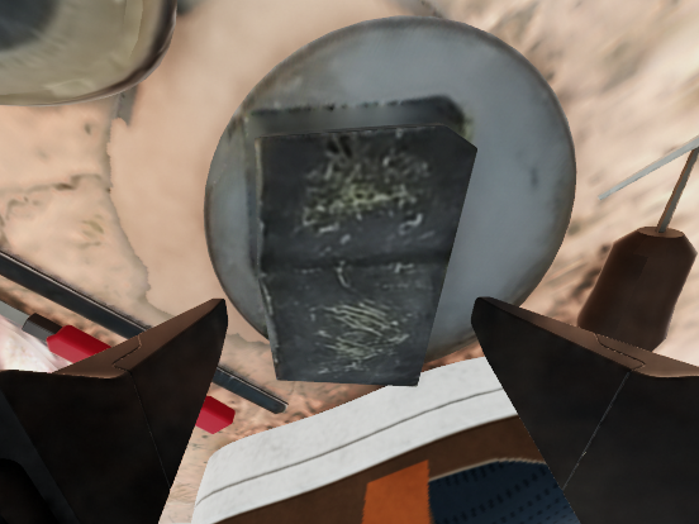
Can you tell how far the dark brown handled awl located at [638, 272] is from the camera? 11.4 centimetres.
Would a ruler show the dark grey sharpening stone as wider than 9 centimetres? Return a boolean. False
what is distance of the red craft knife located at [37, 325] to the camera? 15.4 centimetres.
